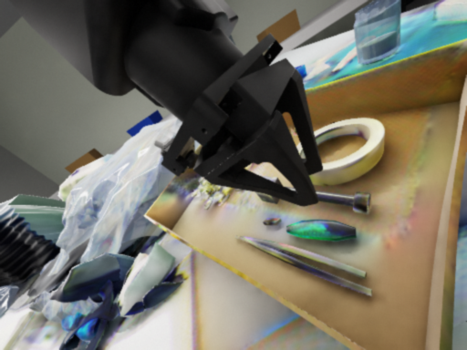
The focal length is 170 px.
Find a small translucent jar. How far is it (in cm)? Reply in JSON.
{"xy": [370, 41], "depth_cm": 41.2}
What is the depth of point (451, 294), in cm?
7.3
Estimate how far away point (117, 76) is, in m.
0.094
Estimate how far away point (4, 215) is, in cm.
50.0
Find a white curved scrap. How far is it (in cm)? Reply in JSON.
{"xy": [148, 272], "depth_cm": 23.9}
